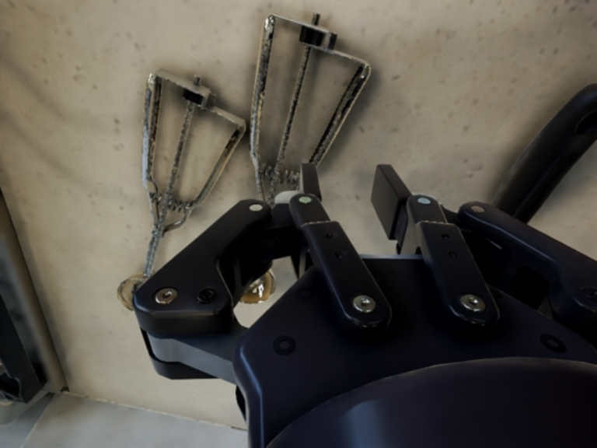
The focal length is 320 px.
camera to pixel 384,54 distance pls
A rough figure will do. 18 cm
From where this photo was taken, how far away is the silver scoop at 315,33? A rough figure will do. 17 cm
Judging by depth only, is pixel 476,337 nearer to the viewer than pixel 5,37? yes
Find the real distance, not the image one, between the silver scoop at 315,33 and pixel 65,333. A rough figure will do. 44 cm
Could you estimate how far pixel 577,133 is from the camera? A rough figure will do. 18 cm
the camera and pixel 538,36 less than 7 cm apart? no
